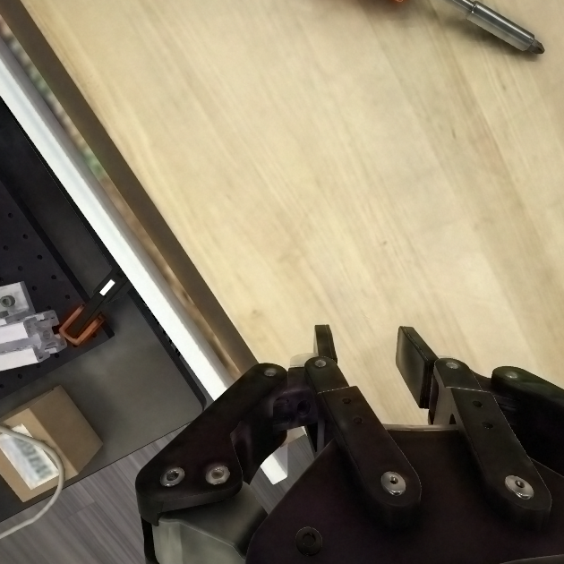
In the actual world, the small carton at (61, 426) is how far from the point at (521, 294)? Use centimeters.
48.3
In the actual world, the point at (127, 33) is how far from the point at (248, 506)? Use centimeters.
28.0
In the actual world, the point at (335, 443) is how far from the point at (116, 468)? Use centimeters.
147.3
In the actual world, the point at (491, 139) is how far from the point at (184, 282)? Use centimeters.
29.4
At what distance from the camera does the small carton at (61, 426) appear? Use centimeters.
39.6
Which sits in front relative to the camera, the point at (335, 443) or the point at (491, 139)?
point at (335, 443)
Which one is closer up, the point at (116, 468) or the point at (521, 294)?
point at (521, 294)
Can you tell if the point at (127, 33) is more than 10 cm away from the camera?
Yes
